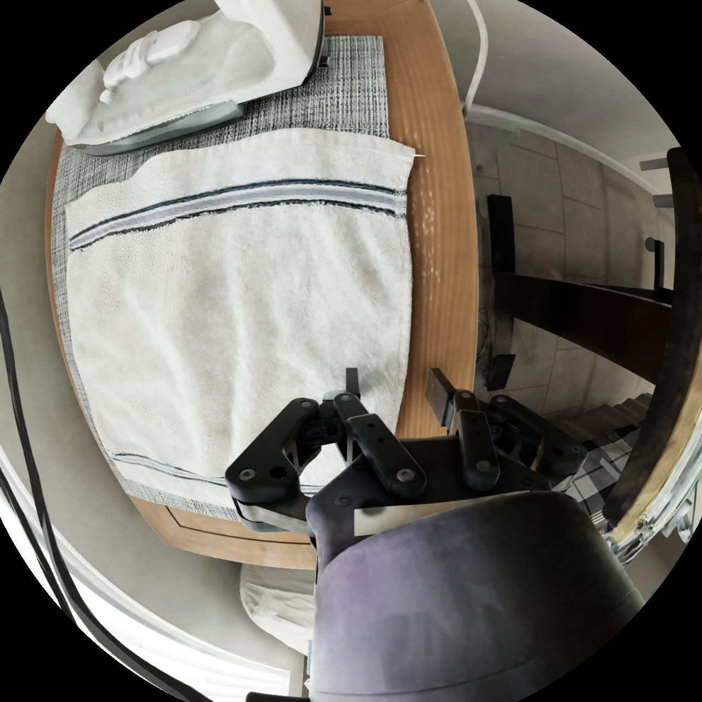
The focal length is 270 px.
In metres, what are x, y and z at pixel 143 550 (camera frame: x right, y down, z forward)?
(-0.387, 0.373, 0.292)

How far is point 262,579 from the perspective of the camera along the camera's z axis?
1.420 ft

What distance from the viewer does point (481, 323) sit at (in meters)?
0.81

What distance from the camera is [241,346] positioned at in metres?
0.17

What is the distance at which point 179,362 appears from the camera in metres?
0.15

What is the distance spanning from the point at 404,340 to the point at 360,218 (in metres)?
0.08

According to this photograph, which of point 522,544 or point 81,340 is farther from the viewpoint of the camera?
point 81,340

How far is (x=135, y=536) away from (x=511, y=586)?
1.884 ft

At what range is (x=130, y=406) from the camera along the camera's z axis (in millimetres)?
182

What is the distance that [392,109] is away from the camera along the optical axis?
123mm

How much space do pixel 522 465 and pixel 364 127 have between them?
0.20 metres

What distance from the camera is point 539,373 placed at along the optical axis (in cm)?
87.6

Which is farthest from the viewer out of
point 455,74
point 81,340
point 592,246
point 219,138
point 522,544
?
point 592,246

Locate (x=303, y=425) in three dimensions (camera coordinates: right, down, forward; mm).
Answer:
(-20, 31, 106)

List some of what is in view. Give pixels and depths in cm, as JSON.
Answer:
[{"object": "white power cord", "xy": [465, 112], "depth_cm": 13.1}, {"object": "white clothes iron", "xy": [219, 88], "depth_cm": 8.3}]

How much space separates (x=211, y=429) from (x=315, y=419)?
0.388 ft

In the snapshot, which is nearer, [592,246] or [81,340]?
[81,340]

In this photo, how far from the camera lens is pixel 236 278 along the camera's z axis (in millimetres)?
149
